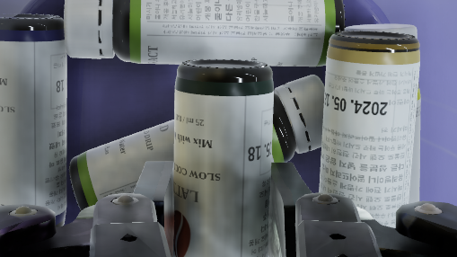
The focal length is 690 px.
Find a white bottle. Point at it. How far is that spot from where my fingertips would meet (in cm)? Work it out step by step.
Where the fingertips would meet: at (219, 201), depth ~ 18.1 cm
White bottle: at (239, 208), depth ~ 15.8 cm
Ahead = object depth - fingertip depth = 15.8 - 18.1 = -2.3 cm
Right of the fingertips ~ 0.4 cm
Down from the fingertips ~ -0.2 cm
Distance = sqrt(ahead**2 + right**2 + down**2) = sqrt((-2.3)**2 + 0.4**2 + (-0.2)**2) = 2.3 cm
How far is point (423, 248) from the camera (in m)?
0.127
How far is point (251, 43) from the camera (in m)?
0.189
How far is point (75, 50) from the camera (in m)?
0.190
